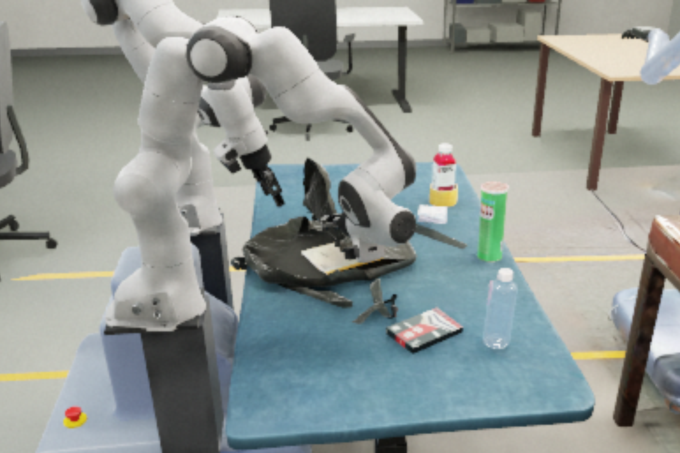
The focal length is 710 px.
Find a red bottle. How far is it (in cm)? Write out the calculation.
Position in the image: (446, 178)
Opposite edges: (442, 189), (445, 153)
Span in pixels = √((445 − 442)² + (189 − 153)²) = 36 px
Real span ≈ 11.4 cm
Depth = focal length × real span / span in pixels = 710 × 11.4 / 36 = 224.8 cm
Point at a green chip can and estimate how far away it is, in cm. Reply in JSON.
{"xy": [494, 221], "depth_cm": 184.9}
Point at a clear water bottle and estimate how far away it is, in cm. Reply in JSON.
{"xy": [499, 300], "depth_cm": 148.6}
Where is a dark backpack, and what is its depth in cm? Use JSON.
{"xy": [268, 252], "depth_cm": 191.4}
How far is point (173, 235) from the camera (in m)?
1.540
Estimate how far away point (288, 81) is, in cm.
135.1
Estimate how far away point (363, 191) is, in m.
1.440
